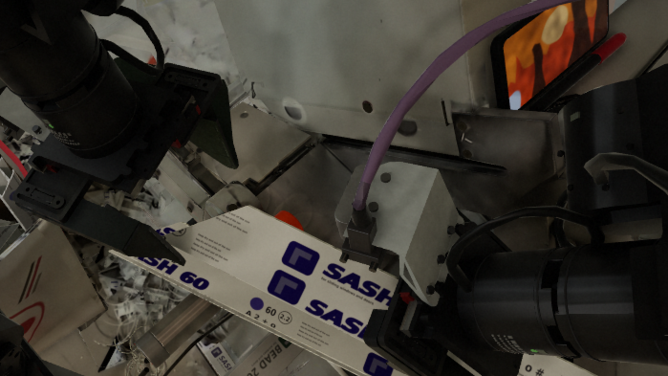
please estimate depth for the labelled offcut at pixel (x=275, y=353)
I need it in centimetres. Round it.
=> 64 cm.
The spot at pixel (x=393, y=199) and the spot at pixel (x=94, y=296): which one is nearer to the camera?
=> The spot at pixel (x=393, y=199).
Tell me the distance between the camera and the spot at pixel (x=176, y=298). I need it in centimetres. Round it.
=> 136 cm.
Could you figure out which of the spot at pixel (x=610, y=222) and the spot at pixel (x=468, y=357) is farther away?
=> The spot at pixel (x=468, y=357).
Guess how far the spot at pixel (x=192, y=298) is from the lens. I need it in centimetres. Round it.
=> 48 cm.
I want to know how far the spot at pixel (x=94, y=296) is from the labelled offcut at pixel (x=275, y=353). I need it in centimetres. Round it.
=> 77 cm.
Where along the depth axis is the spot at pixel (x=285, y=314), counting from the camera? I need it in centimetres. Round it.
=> 47 cm.
